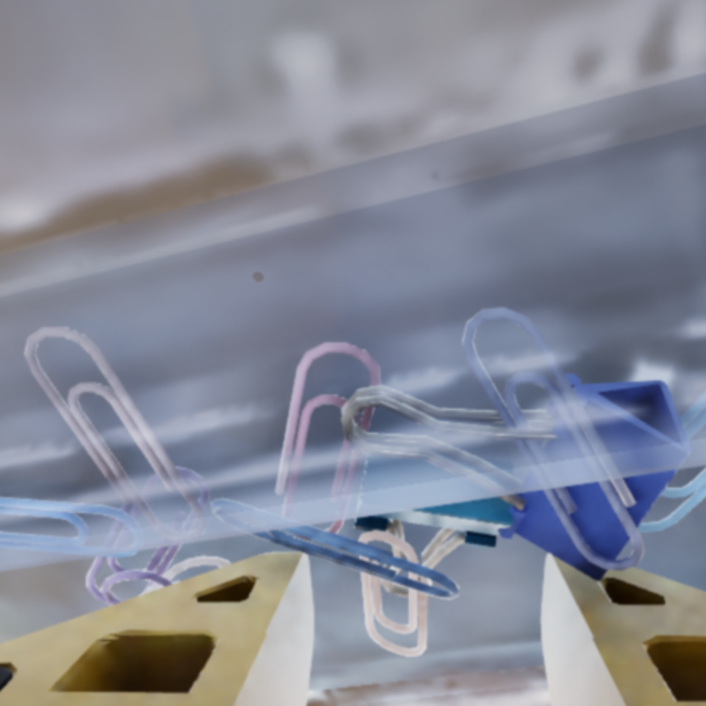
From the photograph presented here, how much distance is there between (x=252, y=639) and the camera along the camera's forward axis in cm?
7.4

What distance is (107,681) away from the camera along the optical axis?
0.253ft

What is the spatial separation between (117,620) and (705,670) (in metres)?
0.054

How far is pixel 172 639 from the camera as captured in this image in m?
0.076

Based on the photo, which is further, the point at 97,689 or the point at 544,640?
the point at 544,640

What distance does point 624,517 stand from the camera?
0.245 feet

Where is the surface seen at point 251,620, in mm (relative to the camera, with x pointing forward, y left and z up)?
(78, 9, -25)

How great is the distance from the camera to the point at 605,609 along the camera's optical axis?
0.254 feet

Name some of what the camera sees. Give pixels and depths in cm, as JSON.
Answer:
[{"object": "pale pink paper clip", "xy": [410, 629], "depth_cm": 9.9}, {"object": "blue paper clip", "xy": [295, 544], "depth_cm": 9.1}]

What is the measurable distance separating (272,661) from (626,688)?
33 millimetres

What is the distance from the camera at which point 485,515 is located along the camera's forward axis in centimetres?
8.2

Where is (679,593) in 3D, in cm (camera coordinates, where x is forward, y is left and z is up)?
(8.0, -3.2, -2.4)

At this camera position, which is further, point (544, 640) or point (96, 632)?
point (544, 640)

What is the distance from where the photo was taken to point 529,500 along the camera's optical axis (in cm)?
8.2

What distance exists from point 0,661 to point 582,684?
5.2 cm

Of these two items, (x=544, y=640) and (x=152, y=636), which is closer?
(x=152, y=636)

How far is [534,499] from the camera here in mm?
81
